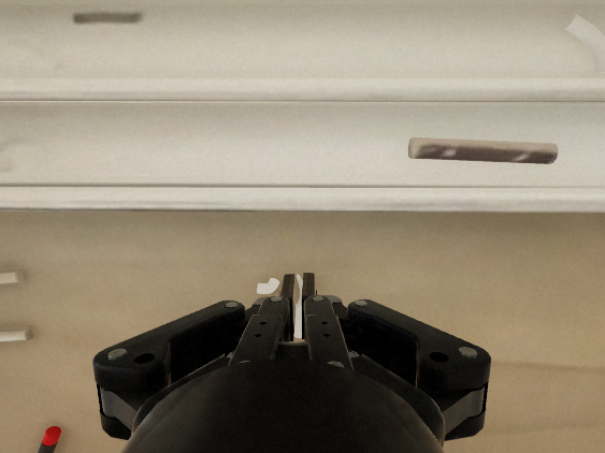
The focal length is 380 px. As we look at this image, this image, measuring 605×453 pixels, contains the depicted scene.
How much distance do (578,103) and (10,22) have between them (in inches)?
9.76

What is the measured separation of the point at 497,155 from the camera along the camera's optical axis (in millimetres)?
163

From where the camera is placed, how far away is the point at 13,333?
0.737ft

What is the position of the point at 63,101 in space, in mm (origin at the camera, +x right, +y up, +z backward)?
(-98, 52, -157)

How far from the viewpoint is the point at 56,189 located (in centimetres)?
17.2

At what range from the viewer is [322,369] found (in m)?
0.072

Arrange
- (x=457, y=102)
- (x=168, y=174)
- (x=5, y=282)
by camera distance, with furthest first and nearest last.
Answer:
1. (x=5, y=282)
2. (x=168, y=174)
3. (x=457, y=102)

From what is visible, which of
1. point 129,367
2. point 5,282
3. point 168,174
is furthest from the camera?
point 5,282

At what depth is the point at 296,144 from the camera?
0.174 metres

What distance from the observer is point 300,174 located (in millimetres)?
177

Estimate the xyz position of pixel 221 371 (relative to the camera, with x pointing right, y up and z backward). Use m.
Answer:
(-0.016, -0.029, -0.074)

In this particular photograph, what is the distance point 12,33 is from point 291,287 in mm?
168

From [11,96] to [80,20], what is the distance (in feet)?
0.146

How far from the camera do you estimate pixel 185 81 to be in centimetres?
14.8

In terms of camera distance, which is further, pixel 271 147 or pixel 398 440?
pixel 271 147

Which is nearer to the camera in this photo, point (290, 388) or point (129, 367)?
point (290, 388)

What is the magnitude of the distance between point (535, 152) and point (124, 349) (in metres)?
0.180

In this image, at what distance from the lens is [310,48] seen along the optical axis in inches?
6.50

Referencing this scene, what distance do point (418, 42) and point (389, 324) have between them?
0.121m

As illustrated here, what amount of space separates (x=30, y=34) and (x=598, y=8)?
0.245 meters

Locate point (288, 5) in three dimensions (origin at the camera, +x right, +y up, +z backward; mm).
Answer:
(-6, 95, -162)

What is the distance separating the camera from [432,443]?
7.0 cm

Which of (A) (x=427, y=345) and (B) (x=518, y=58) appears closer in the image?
(A) (x=427, y=345)
